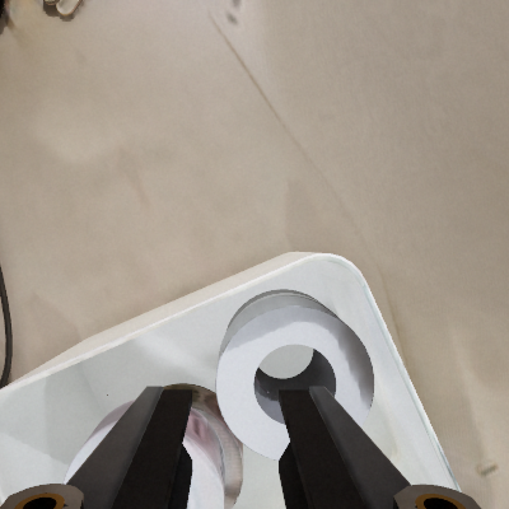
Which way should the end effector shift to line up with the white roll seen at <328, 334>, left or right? right
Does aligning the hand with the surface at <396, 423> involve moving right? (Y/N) Y
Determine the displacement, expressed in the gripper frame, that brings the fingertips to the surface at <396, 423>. right 0.065 m, down 0.025 m, forward 0.067 m
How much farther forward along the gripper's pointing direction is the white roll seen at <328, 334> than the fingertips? 0.039 m
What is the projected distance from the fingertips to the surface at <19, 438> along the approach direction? 0.040 m
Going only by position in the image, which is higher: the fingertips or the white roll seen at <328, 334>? the white roll seen at <328, 334>
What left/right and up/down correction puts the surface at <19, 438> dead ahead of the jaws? left 0.073 m, down 0.019 m
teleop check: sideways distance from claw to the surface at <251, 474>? right 0.008 m
